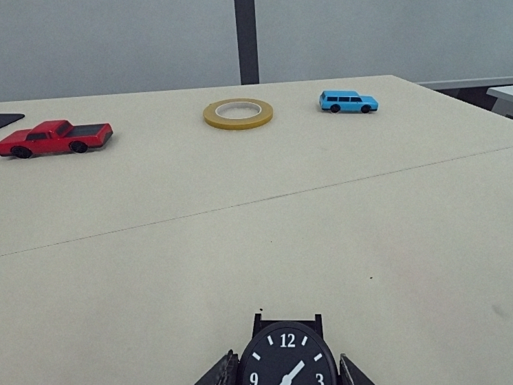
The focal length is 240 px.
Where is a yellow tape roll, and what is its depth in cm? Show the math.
Pixel: (257, 105)
Opposite edges: (202, 114), (272, 114)
Apparent size = 272 - 202 = 70 px
Actual size: about 11.3 cm
Depth = focal length * actual size / apparent size = 240 * 11.3 / 70 = 38.7 cm
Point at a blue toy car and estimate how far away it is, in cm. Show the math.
Pixel: (348, 100)
Opposite edges: (319, 102), (377, 102)
Apparent size = 377 - 319 = 58 px
Actual size: about 10.4 cm
Depth = focal length * actual size / apparent size = 240 * 10.4 / 58 = 43.0 cm
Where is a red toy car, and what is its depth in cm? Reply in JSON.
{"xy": [62, 130], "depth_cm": 29.6}
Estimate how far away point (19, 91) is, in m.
0.519
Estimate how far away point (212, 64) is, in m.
0.627
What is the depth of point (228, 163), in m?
0.291
